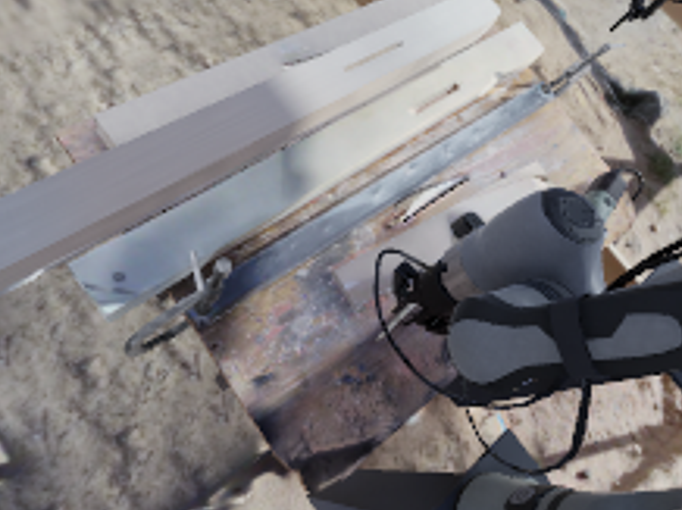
true distance the metal clamp located at (223, 267) to the light wooden plank located at (233, 136) (centimeters)	28.3
true distance the large board located at (223, 204) to the spot at (236, 208) (centimeters)	1.9
true distance the long metal bar located at (408, 179) to the spot at (236, 245) (centimeters)	34.8
true distance the spot at (236, 151) to the spot at (139, 123) (centimeters)	15.2
true distance the spot at (308, 267) to the spot at (452, 35) (centimeters)	54.9
farther from viewpoint the metal clamp located at (223, 267) vs the long metal bar located at (408, 179)	long metal bar
depth reading for the light wooden plank located at (233, 136) (centimeters)	72.3
the spot at (236, 151) depth estimate (centimeters)	71.7
